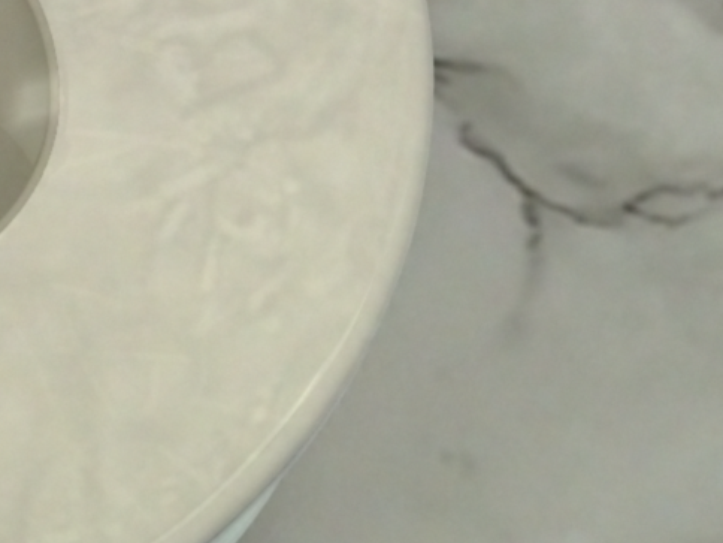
Let me know the depth of the spot at pixel column 550, row 427.
A) 472 millimetres
B) 230 millimetres
Answer: A) 472 millimetres
how far between the spot at pixel column 79, row 421 and the spot at pixel column 69, row 347
Answer: 7 millimetres
What's the depth of the spot at pixel column 69, row 347 in this frame?
A) 534 millimetres
B) 365 millimetres
C) 249 millimetres
D) 170 millimetres
Answer: B) 365 millimetres
What distance separates the spot at pixel column 711, row 138 from the camera?
A) 174 millimetres
B) 341 millimetres
C) 478 millimetres
D) 244 millimetres
Answer: C) 478 millimetres
